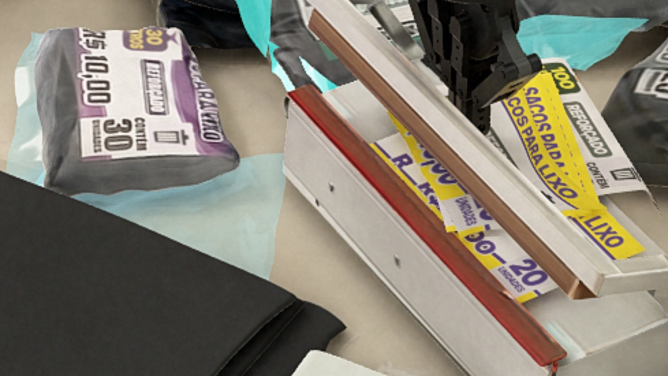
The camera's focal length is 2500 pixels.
At what distance from the camera does point (x=473, y=364) appear?
Answer: About 1.53 metres from the camera.
Distance of point (x=627, y=297) from the lens?
Answer: Somewhere near 1.52 metres.
Range to the loose yellow label near (x=540, y=111)?
Answer: Maybe 1.64 metres.
From the viewpoint of this shot, is point (x=589, y=175) under 3.5 metres away? True or false?
Answer: True.
